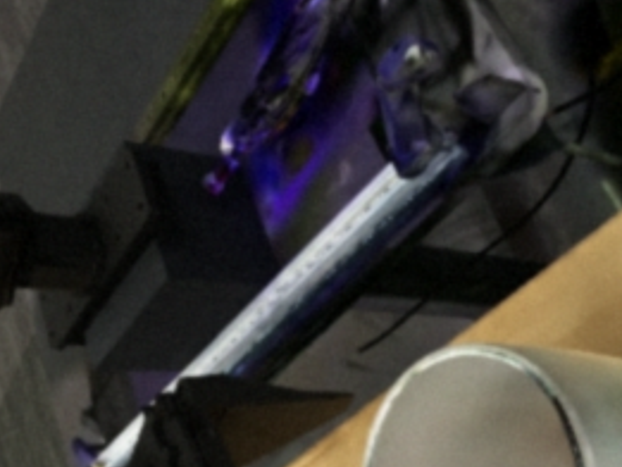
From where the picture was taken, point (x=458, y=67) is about 65.2 cm away.
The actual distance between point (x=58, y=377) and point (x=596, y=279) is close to 83.5 cm.
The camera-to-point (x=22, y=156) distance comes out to 122.7 cm.
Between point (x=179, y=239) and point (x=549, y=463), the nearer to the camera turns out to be point (x=549, y=463).
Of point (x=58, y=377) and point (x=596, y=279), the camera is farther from point (x=58, y=377).
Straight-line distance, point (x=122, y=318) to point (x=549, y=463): 42.0 cm.
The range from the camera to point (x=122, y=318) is 71.0 cm.
